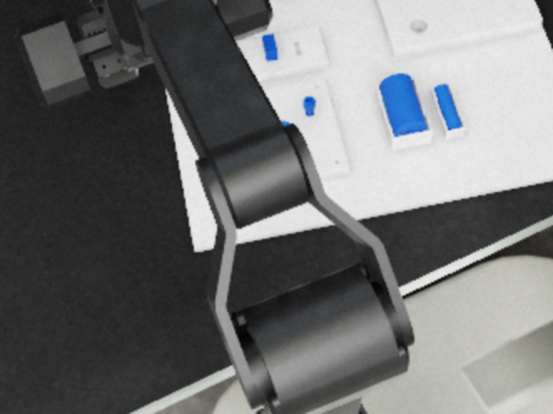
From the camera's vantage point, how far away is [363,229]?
458 millimetres

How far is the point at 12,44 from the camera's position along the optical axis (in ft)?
3.482

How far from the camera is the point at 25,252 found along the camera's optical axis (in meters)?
0.939

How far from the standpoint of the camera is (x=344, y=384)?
1.495 feet

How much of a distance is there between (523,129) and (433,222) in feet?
0.429

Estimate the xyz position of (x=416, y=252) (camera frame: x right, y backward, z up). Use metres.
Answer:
(0.127, -0.917, -0.042)

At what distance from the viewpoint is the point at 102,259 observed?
931 mm

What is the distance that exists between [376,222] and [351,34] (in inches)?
8.52

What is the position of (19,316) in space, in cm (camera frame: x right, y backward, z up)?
(-23.8, -90.7, -10.1)

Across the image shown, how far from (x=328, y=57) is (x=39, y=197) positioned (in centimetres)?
32.4

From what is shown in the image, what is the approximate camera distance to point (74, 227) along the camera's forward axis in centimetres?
94.9

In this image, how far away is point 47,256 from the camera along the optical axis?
0.936 meters

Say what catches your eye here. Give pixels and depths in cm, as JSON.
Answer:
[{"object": "large blue cylinder", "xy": [396, 85], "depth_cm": 95.8}]

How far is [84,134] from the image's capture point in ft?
3.281

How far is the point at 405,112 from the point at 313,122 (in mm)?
90
